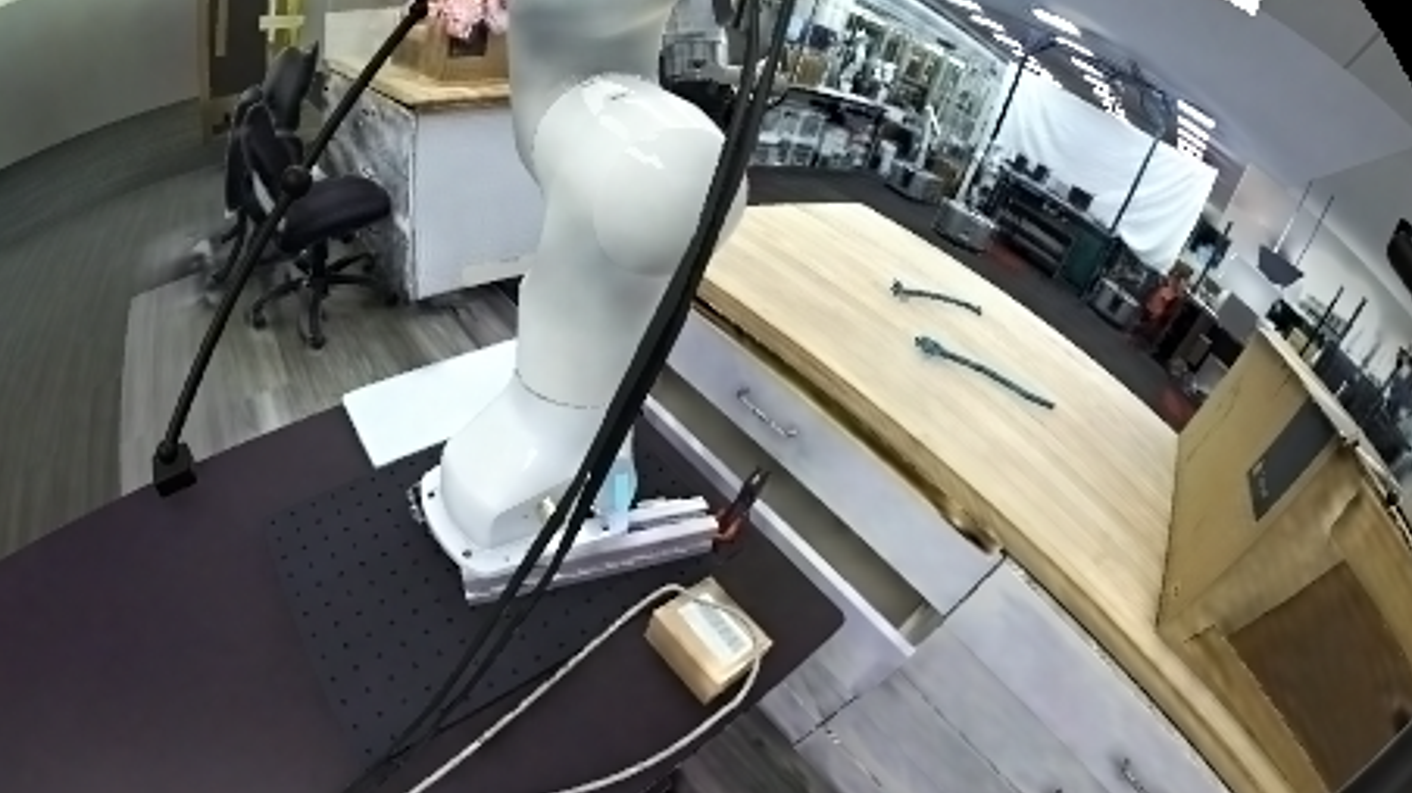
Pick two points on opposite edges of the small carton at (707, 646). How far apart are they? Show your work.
Physical size: about 9.4 cm
Opposite edges: (670, 602), (736, 679)
Size in pixels = sqrt((736 - 670)^2 + (679 - 602)^2) = 101 px
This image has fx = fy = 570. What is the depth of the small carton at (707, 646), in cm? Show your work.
Distance = focal length * physical size / size in pixels = 570 * 9.4 / 101 = 53.0 cm
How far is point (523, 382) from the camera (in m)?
0.456
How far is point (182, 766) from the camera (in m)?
0.328
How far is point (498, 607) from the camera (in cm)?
29.0
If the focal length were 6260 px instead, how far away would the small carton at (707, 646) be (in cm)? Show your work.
Distance = focal length * physical size / size in pixels = 6260 * 9.4 / 101 = 582.6 cm
